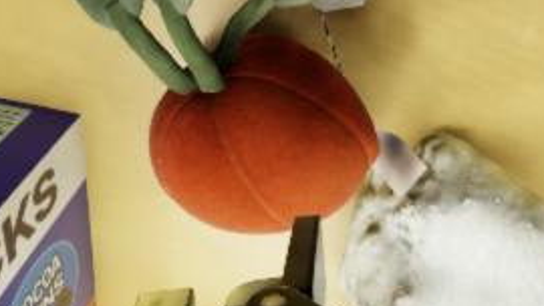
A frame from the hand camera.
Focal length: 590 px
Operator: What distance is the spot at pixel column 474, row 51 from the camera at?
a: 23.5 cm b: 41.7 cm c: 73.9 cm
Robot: a
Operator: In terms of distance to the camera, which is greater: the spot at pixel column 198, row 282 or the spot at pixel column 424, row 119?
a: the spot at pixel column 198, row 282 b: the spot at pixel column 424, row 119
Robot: a
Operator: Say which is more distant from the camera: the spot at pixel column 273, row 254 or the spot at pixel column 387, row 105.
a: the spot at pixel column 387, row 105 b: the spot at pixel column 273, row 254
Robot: b
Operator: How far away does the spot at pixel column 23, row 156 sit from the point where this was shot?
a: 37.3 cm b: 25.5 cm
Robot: b
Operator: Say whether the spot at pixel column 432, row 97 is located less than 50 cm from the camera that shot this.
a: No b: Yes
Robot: b
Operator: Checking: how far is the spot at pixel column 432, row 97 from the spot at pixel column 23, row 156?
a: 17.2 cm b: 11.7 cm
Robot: a
